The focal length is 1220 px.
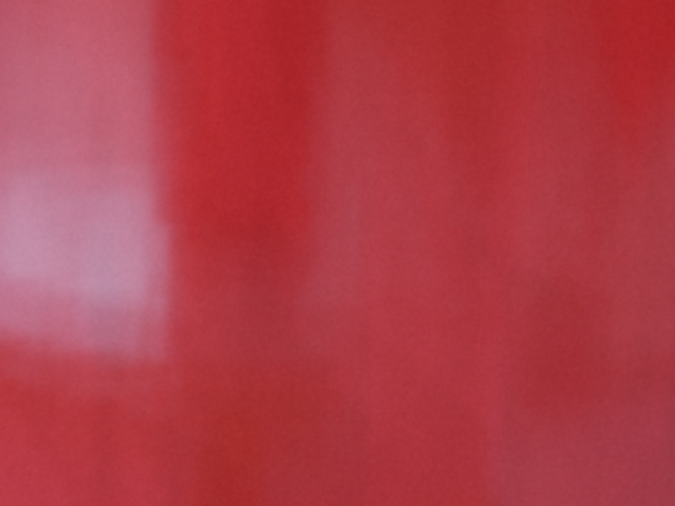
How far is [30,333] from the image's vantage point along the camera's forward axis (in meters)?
0.039

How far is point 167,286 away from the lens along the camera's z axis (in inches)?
1.53

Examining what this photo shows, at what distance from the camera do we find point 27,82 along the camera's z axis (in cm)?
3.8

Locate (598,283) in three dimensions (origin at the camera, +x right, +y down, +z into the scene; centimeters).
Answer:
(0.9, 0.1, 4.2)

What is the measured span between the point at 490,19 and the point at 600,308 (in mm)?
10

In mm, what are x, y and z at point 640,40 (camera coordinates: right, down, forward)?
(10, -7, 41)

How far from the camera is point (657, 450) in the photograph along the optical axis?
44mm

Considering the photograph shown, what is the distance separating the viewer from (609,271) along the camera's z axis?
0.042 meters

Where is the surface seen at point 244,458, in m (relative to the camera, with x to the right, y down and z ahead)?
(-0.003, 0.007, 0.039)

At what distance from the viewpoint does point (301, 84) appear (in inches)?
1.51

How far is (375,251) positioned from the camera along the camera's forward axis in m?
0.039

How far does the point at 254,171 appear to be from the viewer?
0.126ft

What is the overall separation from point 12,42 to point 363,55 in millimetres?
11

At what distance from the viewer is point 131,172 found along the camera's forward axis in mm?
38
